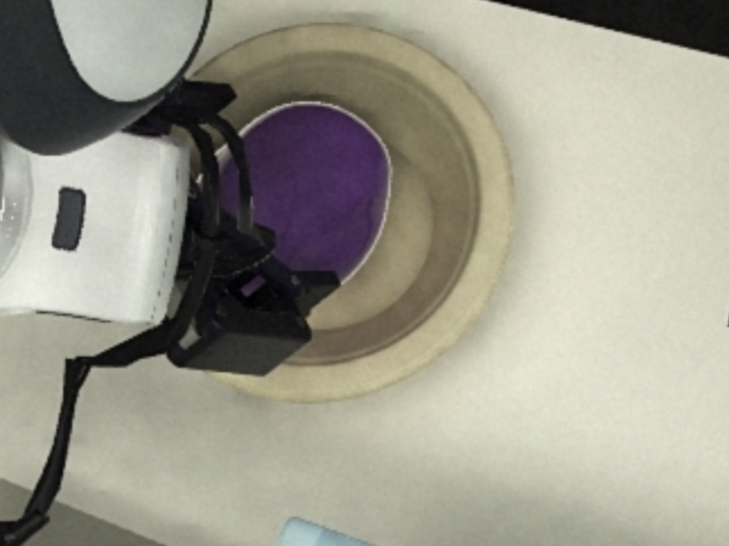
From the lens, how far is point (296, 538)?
944 millimetres

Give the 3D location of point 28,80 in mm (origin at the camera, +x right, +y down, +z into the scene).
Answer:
(-97, -56, 817)

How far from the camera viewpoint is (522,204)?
3.865 ft

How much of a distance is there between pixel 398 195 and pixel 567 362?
0.100 metres

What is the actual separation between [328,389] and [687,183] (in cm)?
17.5

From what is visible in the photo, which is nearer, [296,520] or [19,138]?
[19,138]

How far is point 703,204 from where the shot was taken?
3.841 ft

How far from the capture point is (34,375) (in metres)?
1.178

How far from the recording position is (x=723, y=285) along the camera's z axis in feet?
3.809

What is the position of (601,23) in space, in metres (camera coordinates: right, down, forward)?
(0.170, -0.179, 2.043)

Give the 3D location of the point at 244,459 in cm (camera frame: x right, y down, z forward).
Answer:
(-4.9, 7.6, 116.0)

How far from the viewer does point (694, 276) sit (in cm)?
116.3

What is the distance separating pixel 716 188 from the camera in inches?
46.15

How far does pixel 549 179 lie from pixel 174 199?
0.278 m

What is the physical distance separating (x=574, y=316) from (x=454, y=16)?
5.55 inches

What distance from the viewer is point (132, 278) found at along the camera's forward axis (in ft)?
3.077

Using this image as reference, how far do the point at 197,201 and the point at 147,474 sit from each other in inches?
6.08

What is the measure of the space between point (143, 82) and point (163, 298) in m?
0.126

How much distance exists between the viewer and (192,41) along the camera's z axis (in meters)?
0.855
